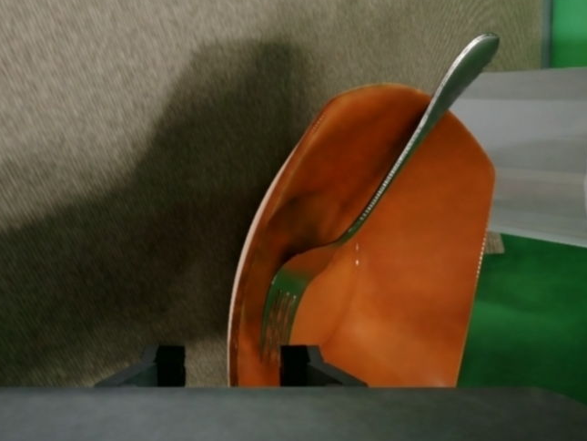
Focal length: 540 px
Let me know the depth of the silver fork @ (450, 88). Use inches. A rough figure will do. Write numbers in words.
Ten inches.
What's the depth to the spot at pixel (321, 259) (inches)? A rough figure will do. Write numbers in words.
Eleven inches.
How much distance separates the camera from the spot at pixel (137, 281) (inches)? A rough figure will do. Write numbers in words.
Nine inches.
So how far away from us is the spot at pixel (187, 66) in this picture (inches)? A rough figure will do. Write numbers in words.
Nine inches.
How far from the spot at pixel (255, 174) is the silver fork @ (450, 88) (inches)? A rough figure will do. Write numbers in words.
Four inches.
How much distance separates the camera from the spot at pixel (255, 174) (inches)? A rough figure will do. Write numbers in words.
Ten inches.
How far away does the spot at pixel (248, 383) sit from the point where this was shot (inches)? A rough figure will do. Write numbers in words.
Nine inches.
